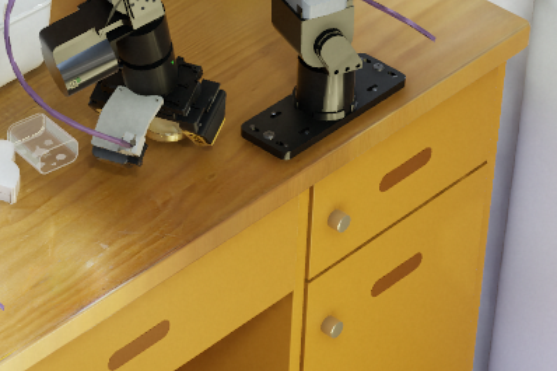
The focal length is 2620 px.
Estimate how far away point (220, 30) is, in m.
2.947
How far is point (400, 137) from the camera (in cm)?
288.9
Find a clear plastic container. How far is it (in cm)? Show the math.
Pixel: (37, 133)
Edge pixels: (18, 121), (66, 163)
Apparent size = √((66 − 18)² + (163 − 121)²) = 64 px
Real size ≈ 6.8 cm
Depth = focal length × real size / apparent size = 2620 × 6.8 / 64 = 278.4 cm
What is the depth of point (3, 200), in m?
2.701
